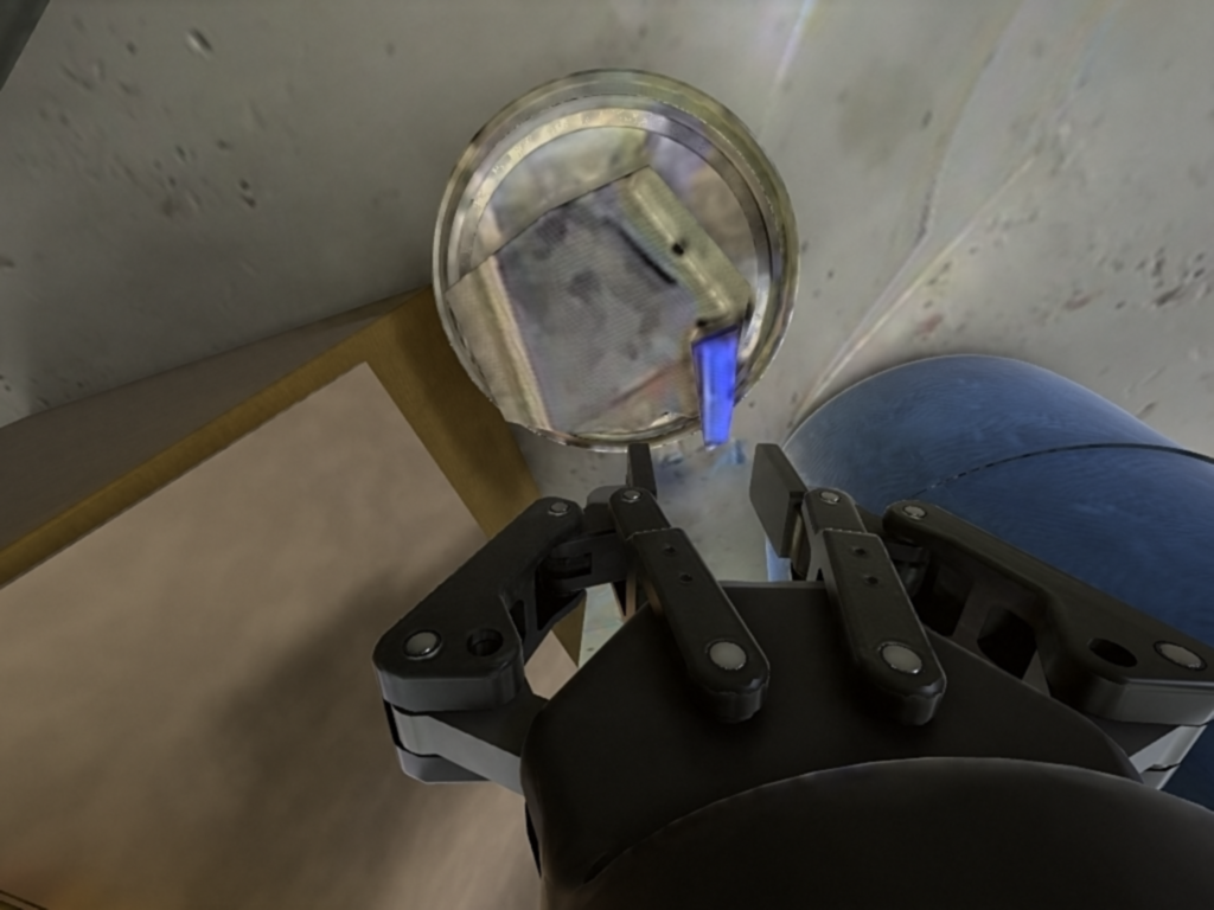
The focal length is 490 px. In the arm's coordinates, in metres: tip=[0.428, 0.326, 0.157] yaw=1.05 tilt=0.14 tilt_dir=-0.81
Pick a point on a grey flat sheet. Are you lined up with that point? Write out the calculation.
Grey flat sheet: at (599, 300)
Going straight down, the gripper lands at: (684, 391)
Offset right in the image ~ -0.039 m
Offset up in the image ~ 0.041 m
Image right, in the arm's axes = (cos(yaw), sin(yaw)) = (cos(1.05), sin(1.05)) = (0.498, 0.867)
Image up, in the arm's axes = (-sin(yaw), cos(yaw)) = (-0.867, 0.498)
Move = offset right * image right + offset up * image up = -0.039 * (0.498, 0.867) + 0.041 * (-0.867, 0.498) = (-0.055, -0.013) m
Goal = tip + move = (0.428, 0.326) + (-0.055, -0.013) = (0.373, 0.313) m
Distance to move = sqrt((-0.055)**2 + (-0.013)**2) = 0.057 m
Lined up (within 0.02 m)? 0.057 >= 0.02, so no
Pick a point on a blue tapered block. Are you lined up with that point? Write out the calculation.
Blue tapered block: at (714, 388)
Going straight down, the gripper lands at: (684, 391)
Offset right in the image ~ 0.013 m
Offset up in the image ~ 0.006 m
Image right, in the arm's axes = (cos(yaw), sin(yaw)) = (cos(1.05), sin(1.05)) = (0.498, 0.867)
Image up, in the arm's axes = (-sin(yaw), cos(yaw)) = (-0.867, 0.498)
Move = offset right * image right + offset up * image up = 0.013 * (0.498, 0.867) + 0.006 * (-0.867, 0.498) = (0.001, 0.014) m
Goal = tip + move = (0.428, 0.326) + (0.001, 0.014) = (0.429, 0.340) m
Distance to move = sqrt(0.001**2 + 0.014**2) = 0.014 m
Lined up (within 0.02 m)? 0.014 < 0.02, so yes
